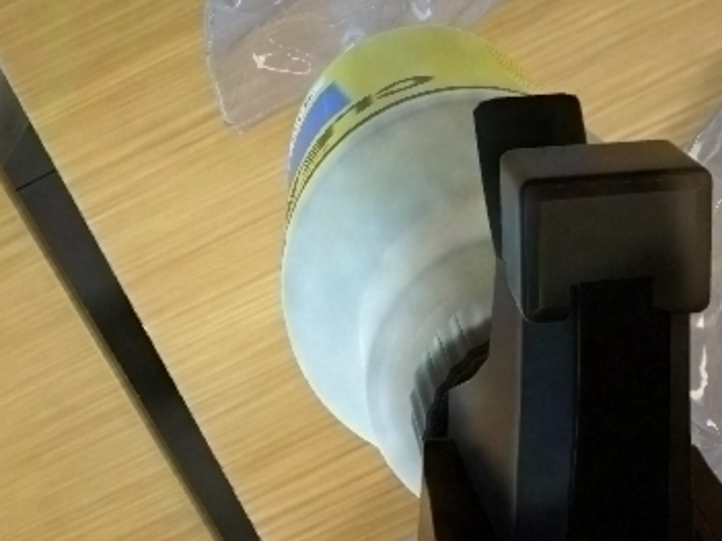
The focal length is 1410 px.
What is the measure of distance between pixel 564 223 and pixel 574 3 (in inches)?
14.64

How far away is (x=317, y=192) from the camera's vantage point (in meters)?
0.24

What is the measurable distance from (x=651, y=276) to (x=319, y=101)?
208 mm

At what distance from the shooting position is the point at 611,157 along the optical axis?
12.6cm

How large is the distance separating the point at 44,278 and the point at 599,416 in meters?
0.39

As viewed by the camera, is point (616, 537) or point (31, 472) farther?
point (31, 472)

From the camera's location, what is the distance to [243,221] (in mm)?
491

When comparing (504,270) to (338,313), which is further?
(338,313)

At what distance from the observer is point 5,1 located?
0.47m

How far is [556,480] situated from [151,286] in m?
0.38

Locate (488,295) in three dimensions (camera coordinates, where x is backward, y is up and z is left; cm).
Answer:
(-18.3, -0.3, -1.7)

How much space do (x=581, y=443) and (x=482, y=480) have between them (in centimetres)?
2.5

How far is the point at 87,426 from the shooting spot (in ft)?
1.67

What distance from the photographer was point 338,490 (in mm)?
522

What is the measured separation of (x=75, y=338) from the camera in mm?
499

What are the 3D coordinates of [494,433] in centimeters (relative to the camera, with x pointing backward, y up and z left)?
(-14.1, -1.6, -1.3)

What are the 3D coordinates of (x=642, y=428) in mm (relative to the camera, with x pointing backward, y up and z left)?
(-125, -14, -25)

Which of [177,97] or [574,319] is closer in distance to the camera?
[574,319]

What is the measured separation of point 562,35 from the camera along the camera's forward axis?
0.48 meters

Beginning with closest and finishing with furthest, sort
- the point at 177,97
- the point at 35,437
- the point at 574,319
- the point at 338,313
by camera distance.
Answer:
the point at 574,319 → the point at 338,313 → the point at 177,97 → the point at 35,437

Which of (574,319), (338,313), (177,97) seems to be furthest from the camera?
(177,97)

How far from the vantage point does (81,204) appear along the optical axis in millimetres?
486
